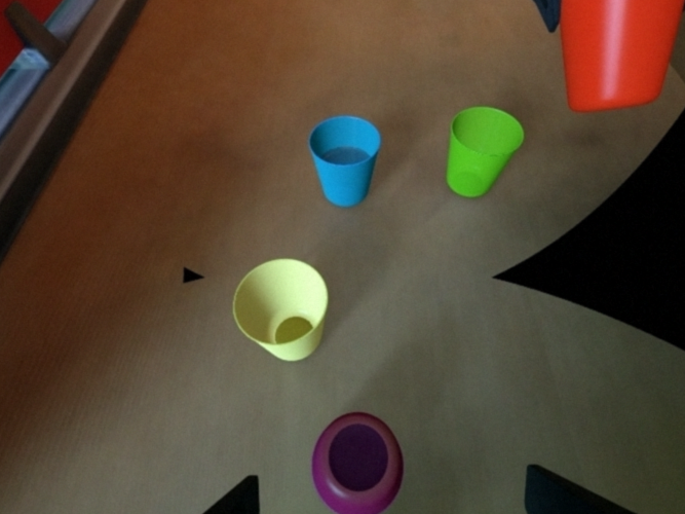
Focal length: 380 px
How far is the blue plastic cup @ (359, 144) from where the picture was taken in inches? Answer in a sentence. The blue plastic cup @ (359, 144) lies at roughly 17.6 inches from the camera.
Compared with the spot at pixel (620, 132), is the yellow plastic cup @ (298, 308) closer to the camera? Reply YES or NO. YES
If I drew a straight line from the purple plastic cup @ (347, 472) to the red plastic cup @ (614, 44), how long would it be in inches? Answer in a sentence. The actual distance between the purple plastic cup @ (347, 472) and the red plastic cup @ (614, 44) is close to 12.8 inches.
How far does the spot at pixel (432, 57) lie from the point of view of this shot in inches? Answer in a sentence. The range from the camera to the spot at pixel (432, 57) is 24.6 inches.
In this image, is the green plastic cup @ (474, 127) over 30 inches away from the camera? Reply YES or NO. NO
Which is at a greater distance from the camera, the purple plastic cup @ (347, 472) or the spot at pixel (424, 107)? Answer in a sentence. Comparing the spot at pixel (424, 107) and the purple plastic cup @ (347, 472), the more distant object is the spot at pixel (424, 107).
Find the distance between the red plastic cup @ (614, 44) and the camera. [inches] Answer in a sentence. The estimated depth of the red plastic cup @ (614, 44) from the camera is 9.4 inches.
